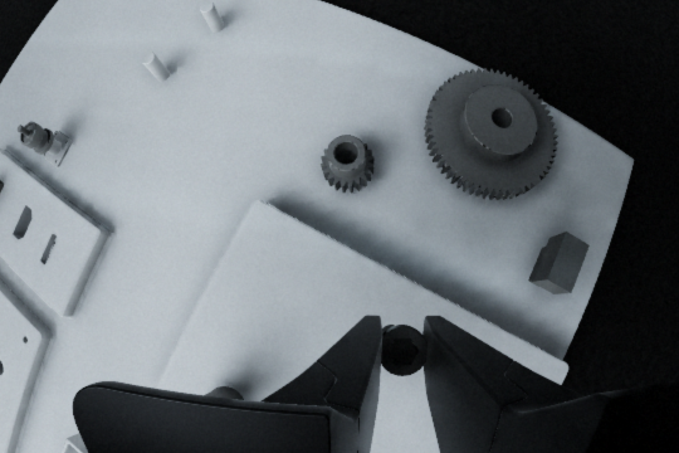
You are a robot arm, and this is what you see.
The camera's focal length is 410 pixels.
Is it a move to the right to line the TCP up with the small grey block seen at (557, 276)? yes
Which way, and how far, should the hand shift sideways to be centered on the grey round disc seen at (501, 125)? 0.053 metres right
How do I reposition the tool tip sideways and up or down so it's aimed at the grey stepped cylinder seen at (34, 132)? 0.177 metres left, then 0.061 metres up
What left-right and up-down translation of the end effector aligns it with the small grey gear, leaving depth alone? 0.010 metres left, then 0.037 metres up
0.04 metres forward along the gripper axis — would that still leave it short of the small grey gear? yes
Vertical misalignment, gripper frame, to the small grey block seen at (557, 276): how much and which way? 0.002 metres up
which way in the cam pic up or down so the jaws face the grey round disc seen at (501, 125) up
